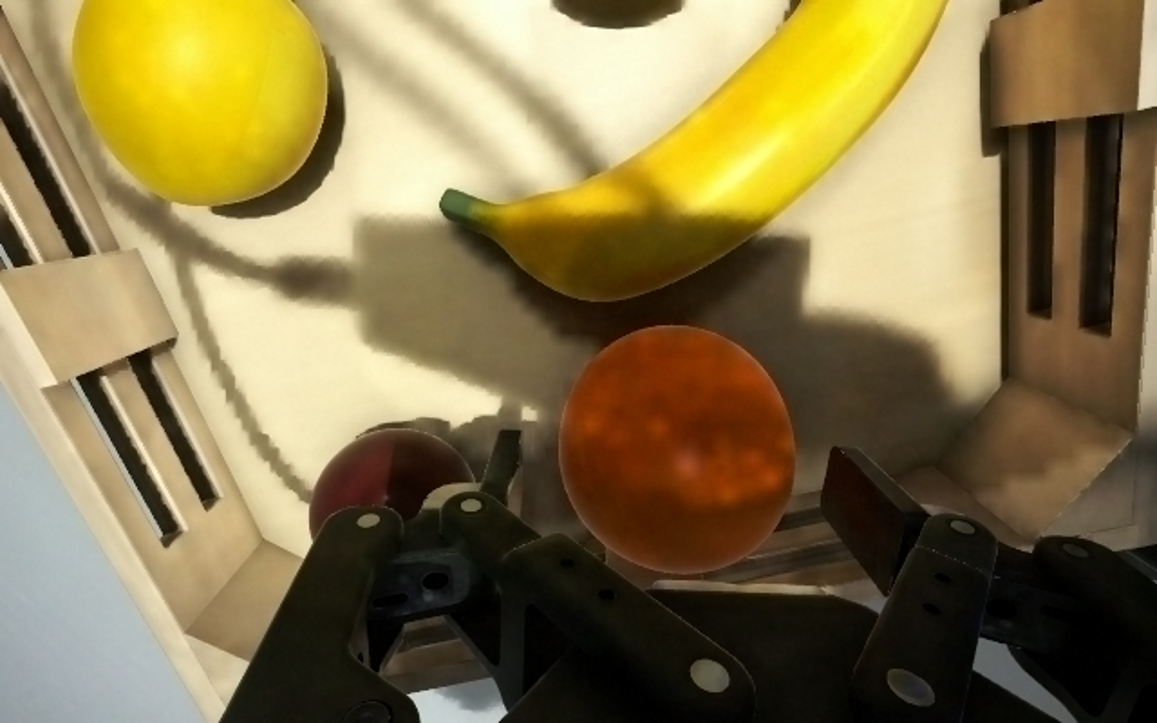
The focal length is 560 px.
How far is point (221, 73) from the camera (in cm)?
12.5
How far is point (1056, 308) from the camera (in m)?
0.173
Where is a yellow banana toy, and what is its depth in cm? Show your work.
Location: (696, 219)
Edges: (515, 260), (931, 39)
Size in pixels = sqrt((931 - 515)**2 + (260 - 39)**2) = 471 px
Real size ~ 12.1 cm
Distance = focal length * real size / size in pixels = 560 * 12.1 / 471 = 14.4 cm
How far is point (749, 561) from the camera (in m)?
0.189
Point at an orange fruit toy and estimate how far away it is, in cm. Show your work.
Location: (630, 438)
Edges: (677, 325), (677, 572)
Size in pixels = 572 - 325 = 247 px
Real size ~ 6.7 cm
Distance = focal length * real size / size in pixels = 560 * 6.7 / 247 = 15.2 cm
